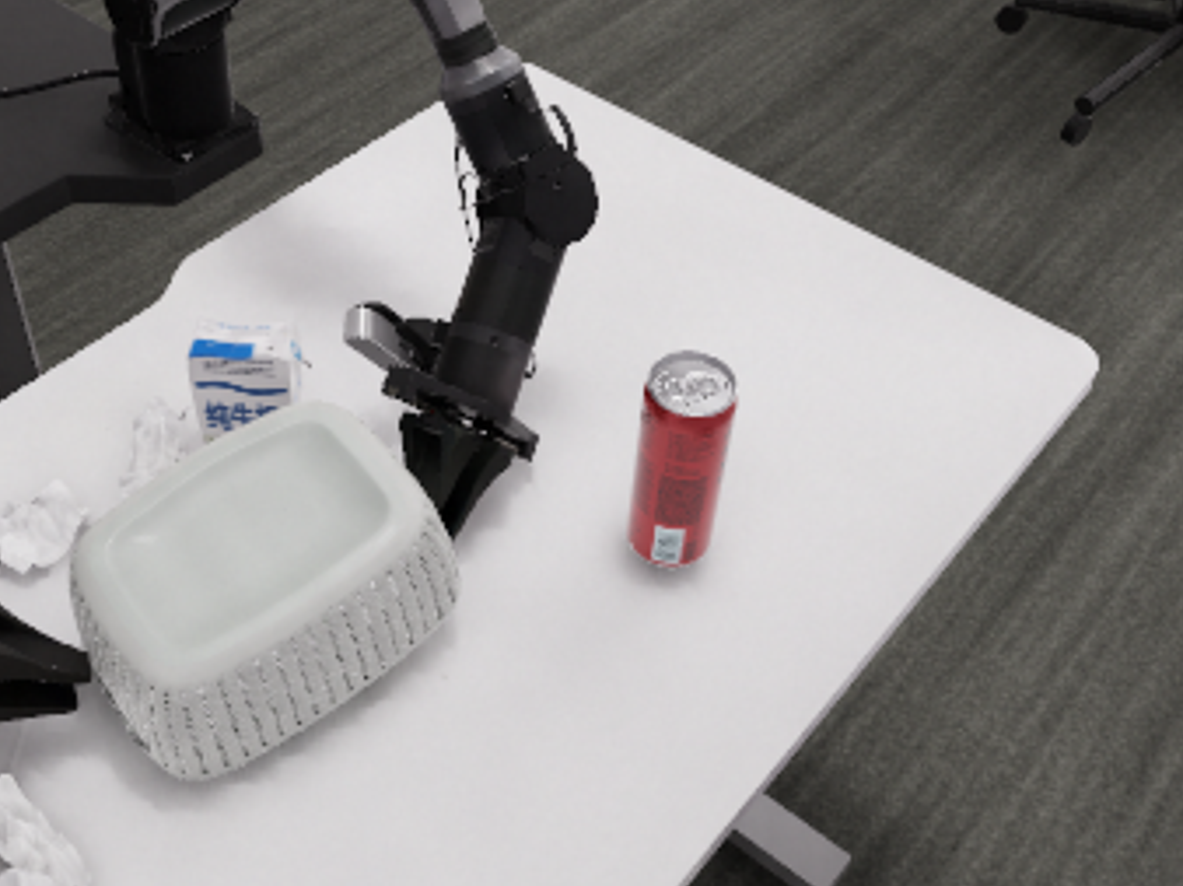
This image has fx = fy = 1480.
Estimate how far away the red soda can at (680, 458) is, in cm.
88.5
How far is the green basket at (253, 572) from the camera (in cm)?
81.5
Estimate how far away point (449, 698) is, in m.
0.88
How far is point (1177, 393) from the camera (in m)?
2.17
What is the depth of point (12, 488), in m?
0.98
